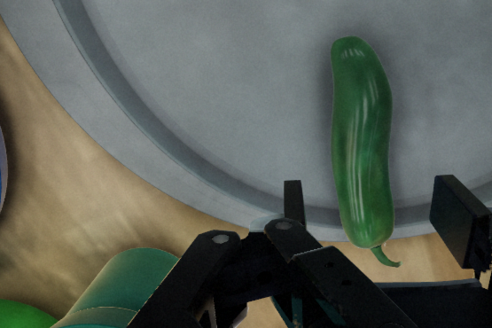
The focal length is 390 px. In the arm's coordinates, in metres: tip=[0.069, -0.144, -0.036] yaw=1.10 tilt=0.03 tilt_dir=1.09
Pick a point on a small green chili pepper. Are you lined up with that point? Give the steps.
Small green chili pepper: at (359, 104)
Where the gripper would land: (351, 171)
Error right in the image ~ 0.002 m
Error up in the image ~ 0.033 m
Image right, in the arm's axes = (cos(yaw), sin(yaw)) = (cos(1.10), sin(1.10)) = (0.454, 0.891)
Image up, in the arm's axes = (-sin(yaw), cos(yaw)) = (-0.891, 0.454)
Move = error right * image right + error up * image up = 0.002 * (0.454, 0.891) + 0.033 * (-0.891, 0.454) = (-0.028, 0.017) m
New position = tip + move = (0.069, -0.144) + (-0.028, 0.017) = (0.041, -0.127) m
Distance to move = sqrt((-0.028)**2 + 0.017**2) = 0.033 m
Lined up (within 0.02 m)? 0.033 >= 0.02, so no
